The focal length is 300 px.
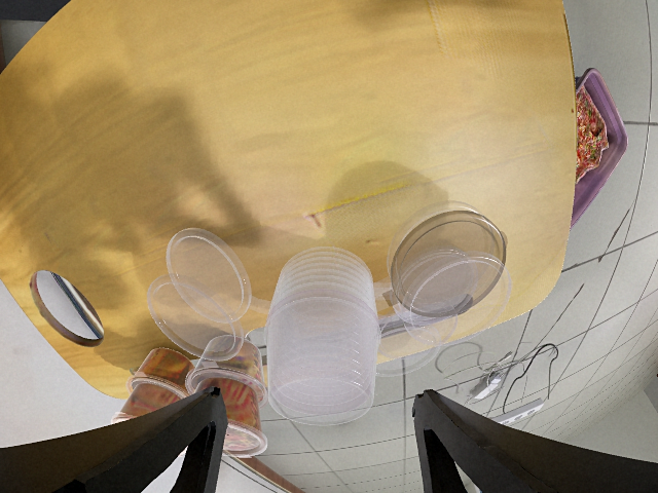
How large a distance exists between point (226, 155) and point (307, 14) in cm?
7.2

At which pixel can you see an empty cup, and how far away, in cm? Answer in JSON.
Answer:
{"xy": [307, 388], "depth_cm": 9.4}

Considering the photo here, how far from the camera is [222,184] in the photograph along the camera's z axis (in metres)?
0.132

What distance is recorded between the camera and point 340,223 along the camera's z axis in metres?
0.147

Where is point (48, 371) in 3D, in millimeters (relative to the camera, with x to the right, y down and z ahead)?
(-415, 185, 273)

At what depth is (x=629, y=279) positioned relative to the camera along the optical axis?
1.778ft

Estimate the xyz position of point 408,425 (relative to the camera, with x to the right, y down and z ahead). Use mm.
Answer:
(241, 544, 768)

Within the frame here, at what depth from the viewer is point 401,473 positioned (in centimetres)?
112.8

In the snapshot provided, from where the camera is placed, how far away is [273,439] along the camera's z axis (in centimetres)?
75.9

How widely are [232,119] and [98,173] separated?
8.1cm

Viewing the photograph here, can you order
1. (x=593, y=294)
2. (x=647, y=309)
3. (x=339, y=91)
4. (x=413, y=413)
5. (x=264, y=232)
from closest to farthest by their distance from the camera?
(x=413, y=413)
(x=339, y=91)
(x=264, y=232)
(x=593, y=294)
(x=647, y=309)

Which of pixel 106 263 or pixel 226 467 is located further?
pixel 226 467

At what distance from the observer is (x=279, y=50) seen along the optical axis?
10.4cm

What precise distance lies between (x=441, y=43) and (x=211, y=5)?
0.333 feet

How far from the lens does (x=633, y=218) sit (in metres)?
0.429

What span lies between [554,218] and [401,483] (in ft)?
5.795

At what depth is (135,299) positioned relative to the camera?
162 millimetres
